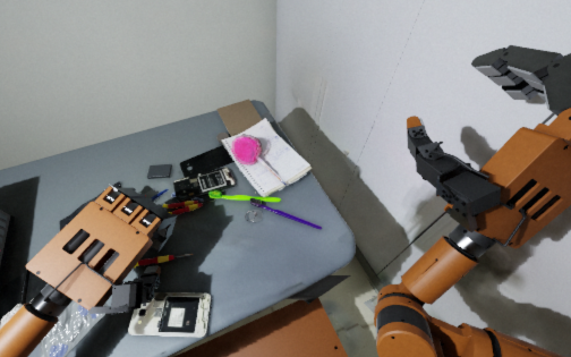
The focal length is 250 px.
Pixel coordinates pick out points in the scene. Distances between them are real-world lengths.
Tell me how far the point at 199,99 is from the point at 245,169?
0.90 metres

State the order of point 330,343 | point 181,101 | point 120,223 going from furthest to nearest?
point 181,101 > point 330,343 > point 120,223

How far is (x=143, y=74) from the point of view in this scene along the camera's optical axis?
1.12 metres

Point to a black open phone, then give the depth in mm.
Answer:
(192, 185), 618 mm

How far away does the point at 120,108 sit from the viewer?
1.18 meters

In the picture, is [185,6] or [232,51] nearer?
[185,6]

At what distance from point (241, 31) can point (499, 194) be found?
4.081 ft

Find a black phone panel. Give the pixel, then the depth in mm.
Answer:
(207, 159), 688 mm

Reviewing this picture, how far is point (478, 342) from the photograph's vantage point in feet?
1.11

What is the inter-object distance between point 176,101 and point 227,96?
0.932 ft

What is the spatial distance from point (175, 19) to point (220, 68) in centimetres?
29.9

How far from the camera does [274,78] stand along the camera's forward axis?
4.859ft

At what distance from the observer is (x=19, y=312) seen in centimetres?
29.5

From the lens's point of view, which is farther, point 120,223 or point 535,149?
point 120,223

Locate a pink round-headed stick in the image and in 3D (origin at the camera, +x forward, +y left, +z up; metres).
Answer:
(248, 150), at (0.621, 0.101, 0.071)

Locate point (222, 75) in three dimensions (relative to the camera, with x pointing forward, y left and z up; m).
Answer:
(1.311, 0.353, 0.550)

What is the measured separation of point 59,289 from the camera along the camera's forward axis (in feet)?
1.05

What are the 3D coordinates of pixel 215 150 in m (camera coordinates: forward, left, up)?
(0.711, 0.212, 0.083)

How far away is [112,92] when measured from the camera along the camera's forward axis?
1107 mm

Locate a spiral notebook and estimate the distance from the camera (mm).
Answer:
(284, 160), 673 mm

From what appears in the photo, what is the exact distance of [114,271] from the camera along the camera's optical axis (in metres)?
0.35
